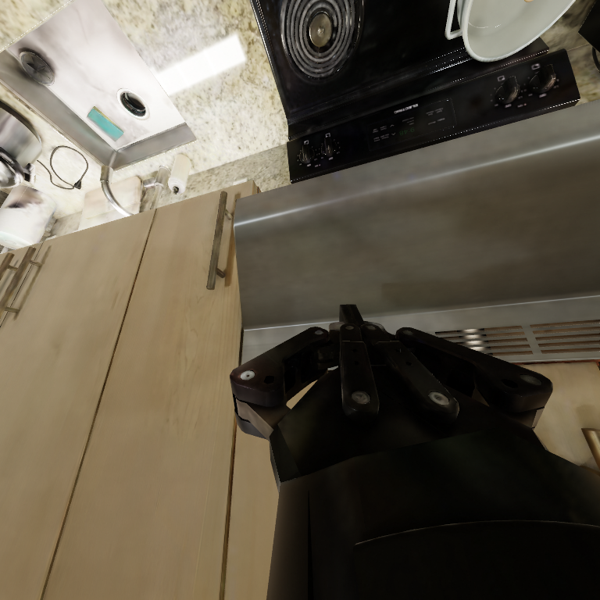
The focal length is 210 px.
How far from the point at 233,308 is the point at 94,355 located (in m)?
0.287

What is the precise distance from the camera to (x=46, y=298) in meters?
0.498

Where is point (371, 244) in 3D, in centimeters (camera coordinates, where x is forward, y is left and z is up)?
(19.9, -6.7, 5.2)

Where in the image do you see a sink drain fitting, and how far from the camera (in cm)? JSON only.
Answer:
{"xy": [35, 67], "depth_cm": 77.6}

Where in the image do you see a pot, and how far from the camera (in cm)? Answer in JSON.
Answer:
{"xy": [462, 8], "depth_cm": 50.9}

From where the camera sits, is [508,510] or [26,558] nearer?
[508,510]

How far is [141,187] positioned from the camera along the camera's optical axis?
1.065 metres

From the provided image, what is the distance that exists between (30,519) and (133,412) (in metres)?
0.203

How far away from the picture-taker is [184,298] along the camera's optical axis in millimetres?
376

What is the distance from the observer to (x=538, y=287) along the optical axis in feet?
0.706

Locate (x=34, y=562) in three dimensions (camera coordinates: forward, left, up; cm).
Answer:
(28.4, 35.6, -35.1)

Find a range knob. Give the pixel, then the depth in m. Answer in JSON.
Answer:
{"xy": [541, 80], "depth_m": 0.533}

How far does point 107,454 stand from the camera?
0.312 meters

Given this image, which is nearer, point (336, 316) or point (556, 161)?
point (556, 161)

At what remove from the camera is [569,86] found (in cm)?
52.8

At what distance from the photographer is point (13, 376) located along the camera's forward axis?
43.2 centimetres

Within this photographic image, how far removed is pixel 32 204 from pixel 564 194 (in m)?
1.872

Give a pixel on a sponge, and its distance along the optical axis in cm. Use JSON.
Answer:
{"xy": [108, 127], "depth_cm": 96.1}

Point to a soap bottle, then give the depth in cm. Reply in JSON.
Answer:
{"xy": [180, 174], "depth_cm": 91.3}

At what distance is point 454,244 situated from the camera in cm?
19.1

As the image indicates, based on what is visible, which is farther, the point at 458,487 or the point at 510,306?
the point at 510,306

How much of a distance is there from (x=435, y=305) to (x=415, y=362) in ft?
0.645
